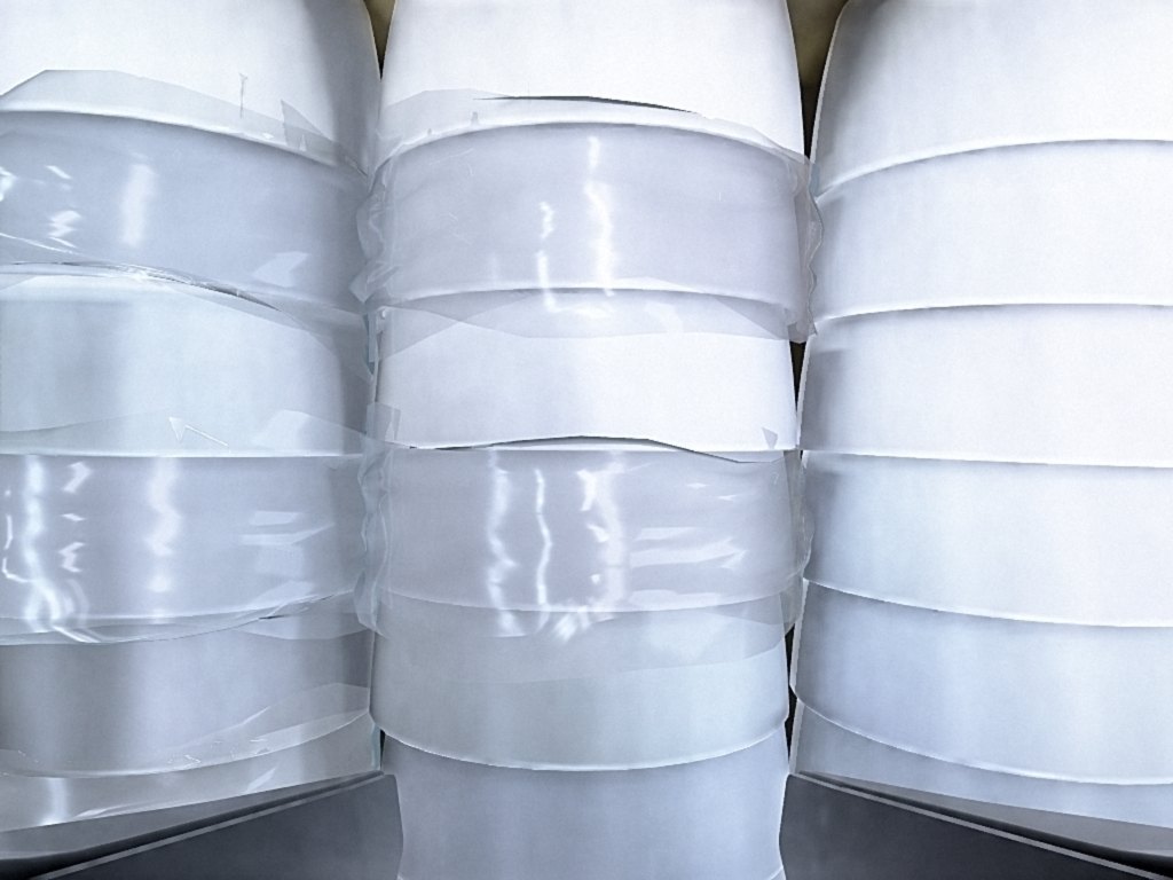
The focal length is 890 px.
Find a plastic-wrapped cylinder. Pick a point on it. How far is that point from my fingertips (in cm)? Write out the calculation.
Where the fingertips would meet: pixel (591, 805), depth ≈ 10.2 cm
Plastic-wrapped cylinder: pixel (483, 565), depth ≈ 19.3 cm
Ahead = object depth − fingertip depth = 19.3 − 10.2 = 9.1 cm
Right of the fingertips ≈ -2.3 cm
Down from the fingertips ≈ -1.5 cm
Distance = √(ahead² + right² + down²) = √(9.1² + (-2.3)² + (-1.5)²) = 9.5 cm
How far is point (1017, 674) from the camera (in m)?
0.202
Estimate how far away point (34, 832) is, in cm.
5.0
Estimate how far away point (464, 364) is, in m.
0.200
